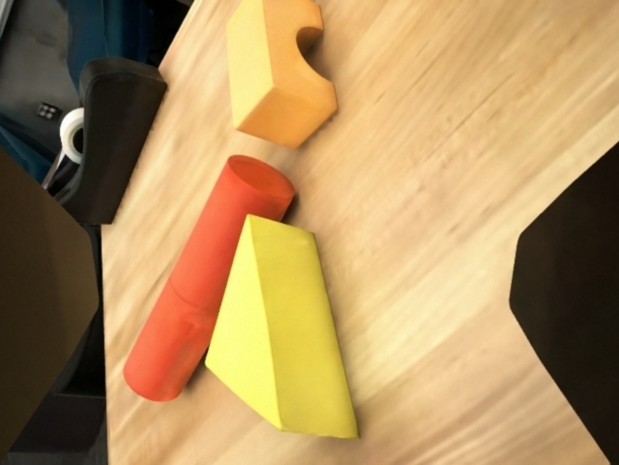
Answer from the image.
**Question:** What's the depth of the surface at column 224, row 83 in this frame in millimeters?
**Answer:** 451 mm.

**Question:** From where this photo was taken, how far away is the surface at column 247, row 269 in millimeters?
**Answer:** 290 mm.

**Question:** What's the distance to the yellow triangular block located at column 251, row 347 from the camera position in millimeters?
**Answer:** 273 mm.

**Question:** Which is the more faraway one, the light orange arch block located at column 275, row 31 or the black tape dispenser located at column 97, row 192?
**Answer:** The black tape dispenser.

